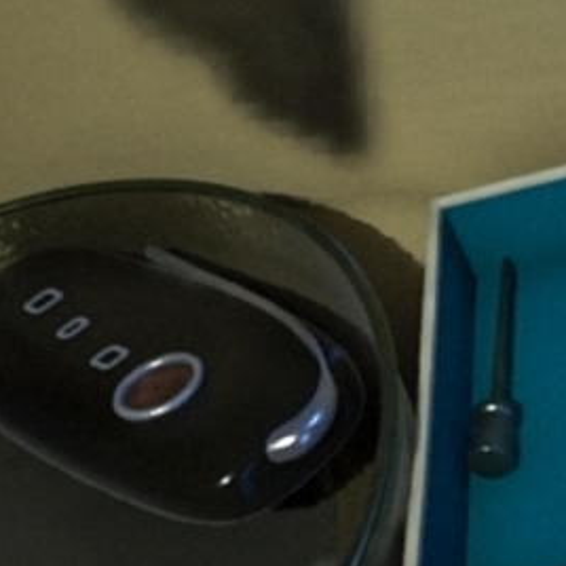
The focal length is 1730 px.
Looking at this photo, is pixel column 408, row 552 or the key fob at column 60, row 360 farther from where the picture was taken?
the key fob at column 60, row 360
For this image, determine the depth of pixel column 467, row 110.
25.5 cm
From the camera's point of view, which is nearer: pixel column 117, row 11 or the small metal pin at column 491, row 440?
the small metal pin at column 491, row 440
